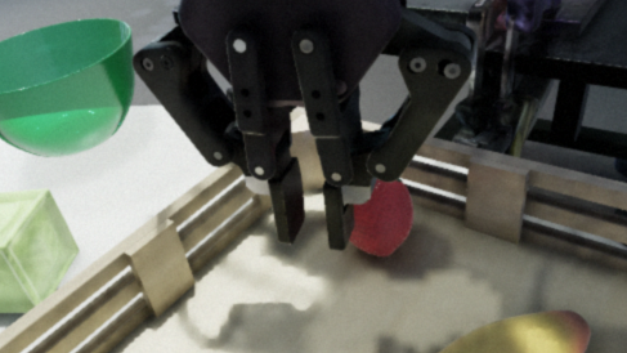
closer to viewer the yellow-green cube seen at column 5, row 259 vs the yellow banana seen at column 528, row 349: yellow banana
pixel column 366, row 7 camera distance (centimeters): 17.6
range to pixel column 102, row 308 (centimeters): 26.6
the green bowl seen at column 72, row 107 camera depth (centimeters): 40.7
pixel column 370, row 224 vs pixel column 451, row 26 farther: pixel column 370, row 224
est. distance the green bowl seen at column 72, row 107 to the yellow-green cube seen at column 5, row 259 (centimeters): 15.5
Euclidean distance the yellow banana seen at column 528, row 349 to pixel column 366, row 7 (centimeters): 14.9
pixel column 50, row 343 distance from lens (centimeters): 24.9
